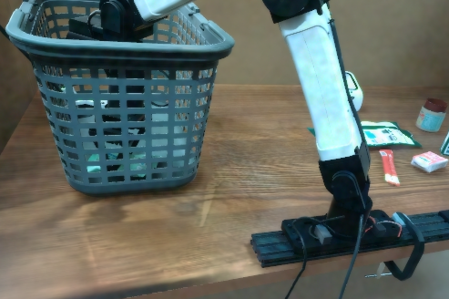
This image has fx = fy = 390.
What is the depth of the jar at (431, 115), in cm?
115.9
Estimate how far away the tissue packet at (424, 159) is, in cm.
91.4
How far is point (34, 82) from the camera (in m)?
1.004
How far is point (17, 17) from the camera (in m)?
0.538
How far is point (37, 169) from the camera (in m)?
0.736
